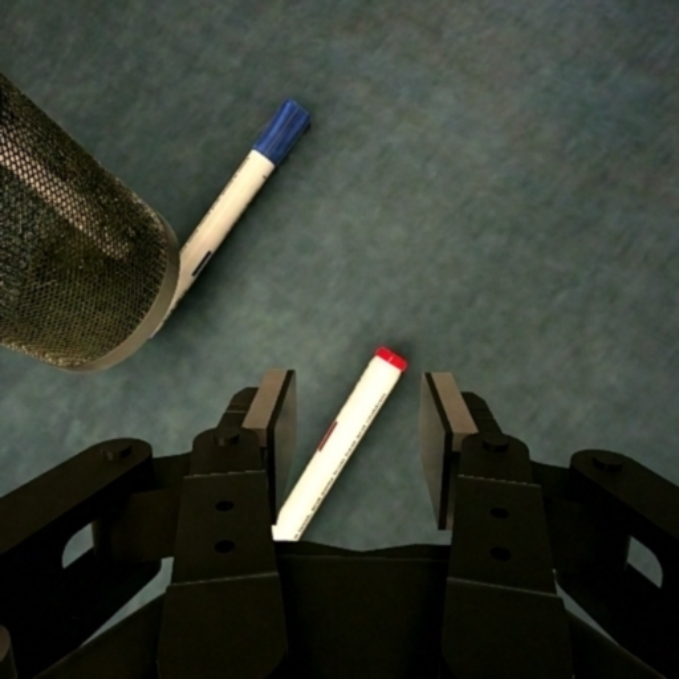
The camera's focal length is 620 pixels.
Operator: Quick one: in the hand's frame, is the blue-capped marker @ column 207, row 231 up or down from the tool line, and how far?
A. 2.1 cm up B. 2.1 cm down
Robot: A.
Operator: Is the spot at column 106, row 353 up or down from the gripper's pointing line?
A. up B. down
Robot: B.
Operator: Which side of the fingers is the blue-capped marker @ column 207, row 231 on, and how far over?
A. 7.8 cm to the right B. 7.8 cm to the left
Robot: B.
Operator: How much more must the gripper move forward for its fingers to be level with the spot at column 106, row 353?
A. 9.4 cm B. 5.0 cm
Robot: A.
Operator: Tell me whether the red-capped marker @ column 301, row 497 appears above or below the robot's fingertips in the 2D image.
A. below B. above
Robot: A.
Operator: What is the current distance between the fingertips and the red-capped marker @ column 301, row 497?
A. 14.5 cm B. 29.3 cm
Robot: A.
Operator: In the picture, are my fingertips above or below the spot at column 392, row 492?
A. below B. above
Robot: B.
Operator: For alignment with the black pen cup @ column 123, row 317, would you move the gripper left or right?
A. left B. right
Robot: A.
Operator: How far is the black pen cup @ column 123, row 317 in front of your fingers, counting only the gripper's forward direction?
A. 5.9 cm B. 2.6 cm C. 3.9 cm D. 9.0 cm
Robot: D.
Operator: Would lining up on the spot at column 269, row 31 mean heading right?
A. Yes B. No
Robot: B.
